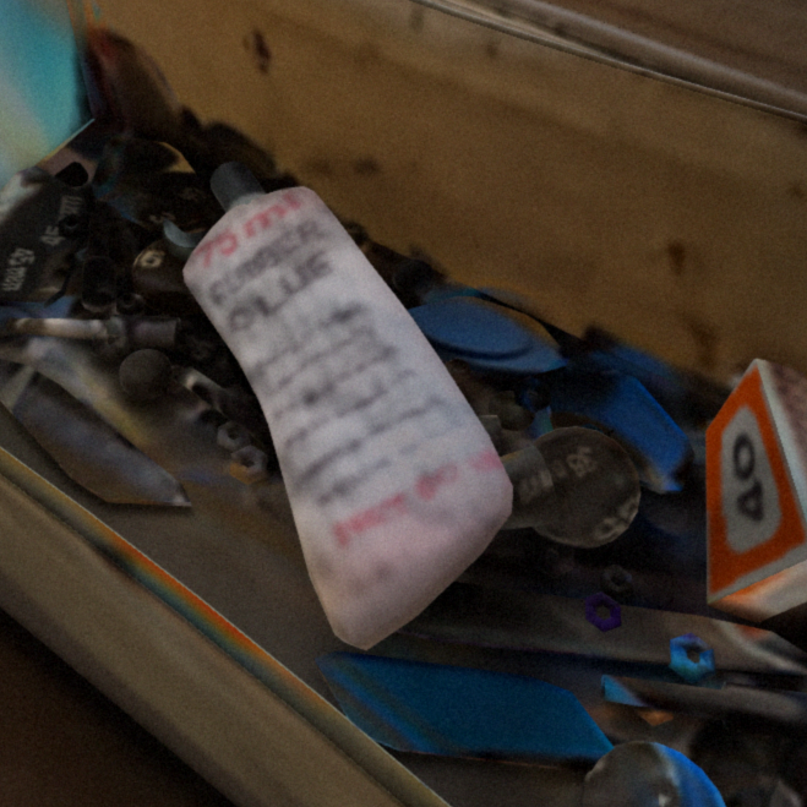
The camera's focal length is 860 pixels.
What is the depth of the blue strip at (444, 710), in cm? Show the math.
Real size: about 6.4 cm
Opposite edges: (334, 696), (602, 731)
Size in pixels = sqrt((602 - 334)^2 + (731 - 696)^2) = 270 px
Depth = focal length * real size / size in pixels = 860 * 6.4 / 270 = 20.4 cm
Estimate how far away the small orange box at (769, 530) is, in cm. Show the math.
Real size: about 5.7 cm
Opposite edges: (726, 400), (795, 606)
Size in pixels = sqrt((795 - 726)^2 + (606 - 400)^2) = 217 px
Depth = focal length * real size / size in pixels = 860 * 5.7 / 217 = 22.6 cm
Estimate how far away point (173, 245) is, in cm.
28.5
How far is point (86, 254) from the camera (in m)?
0.295
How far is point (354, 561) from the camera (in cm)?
19.1
